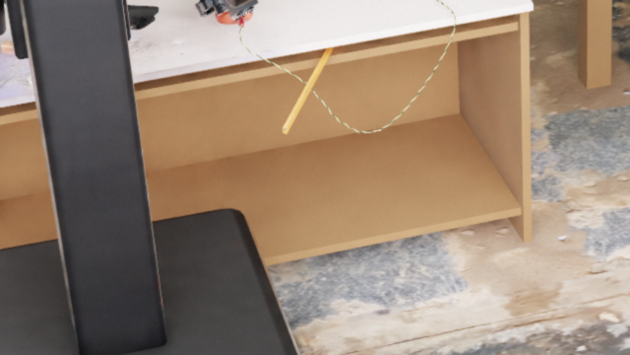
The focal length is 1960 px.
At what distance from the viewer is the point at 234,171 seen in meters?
4.116

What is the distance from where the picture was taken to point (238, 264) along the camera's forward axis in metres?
3.508

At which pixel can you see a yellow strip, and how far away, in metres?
(306, 88), 3.519 metres

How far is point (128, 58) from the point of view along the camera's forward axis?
9.951ft

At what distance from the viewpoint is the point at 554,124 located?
4342 millimetres

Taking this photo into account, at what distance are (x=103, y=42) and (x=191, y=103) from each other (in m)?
1.080

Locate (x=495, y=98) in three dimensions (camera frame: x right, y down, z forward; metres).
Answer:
(0.364, -0.160, 3.955)

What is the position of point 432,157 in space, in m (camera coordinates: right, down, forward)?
(0.246, -0.042, 4.107)

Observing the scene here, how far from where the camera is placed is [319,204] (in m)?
3.982

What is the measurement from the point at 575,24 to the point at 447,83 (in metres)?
0.652

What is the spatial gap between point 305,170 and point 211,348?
0.868 meters

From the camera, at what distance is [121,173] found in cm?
312.5

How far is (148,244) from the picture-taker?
126.18 inches

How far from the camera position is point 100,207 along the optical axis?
3.149 m

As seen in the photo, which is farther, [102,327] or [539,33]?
[539,33]

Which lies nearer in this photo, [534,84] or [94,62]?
[94,62]

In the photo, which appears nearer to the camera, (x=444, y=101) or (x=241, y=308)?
(x=241, y=308)

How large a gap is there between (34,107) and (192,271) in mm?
414
